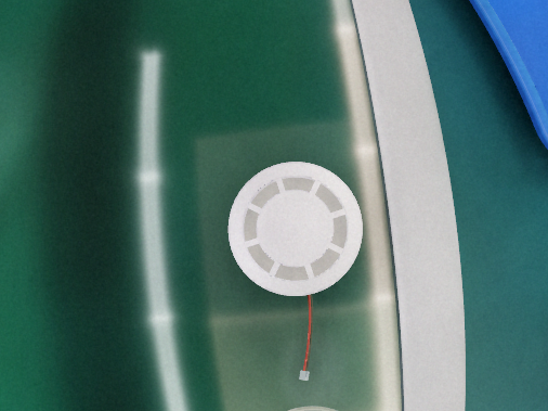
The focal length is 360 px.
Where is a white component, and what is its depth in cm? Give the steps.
Location: (288, 221)
Opposite edges: (229, 241), (335, 282)
Size in pixels = √((335 - 229)² + (282 - 241)²) = 114 px
Real size ≈ 4.8 cm
Depth = focal length · real size / size in pixels = 360 · 4.8 / 114 = 15.2 cm
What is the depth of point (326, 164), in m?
0.21
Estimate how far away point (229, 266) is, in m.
0.21
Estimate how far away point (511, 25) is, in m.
0.20
